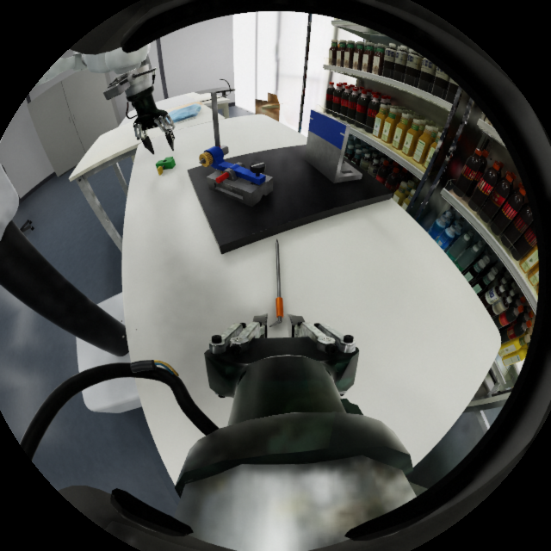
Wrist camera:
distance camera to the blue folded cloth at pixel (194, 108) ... 33 inches.
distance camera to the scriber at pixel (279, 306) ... 10 inches.
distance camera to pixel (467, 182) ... 22 inches.
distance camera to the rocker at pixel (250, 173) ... 13 inches.
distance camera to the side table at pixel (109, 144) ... 29 inches.
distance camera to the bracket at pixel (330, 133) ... 14 inches.
